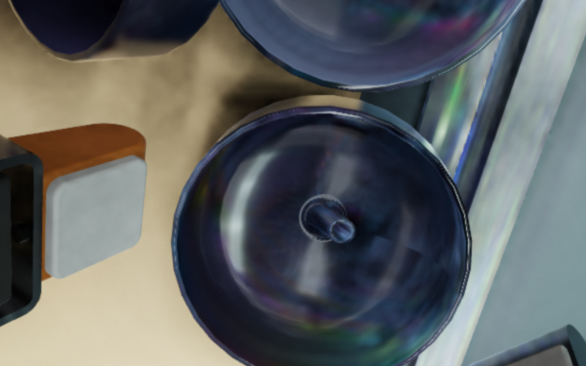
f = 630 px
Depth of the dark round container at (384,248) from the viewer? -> 7.3 in
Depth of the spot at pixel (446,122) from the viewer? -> 7.2 in
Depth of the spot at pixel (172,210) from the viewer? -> 7.4 in
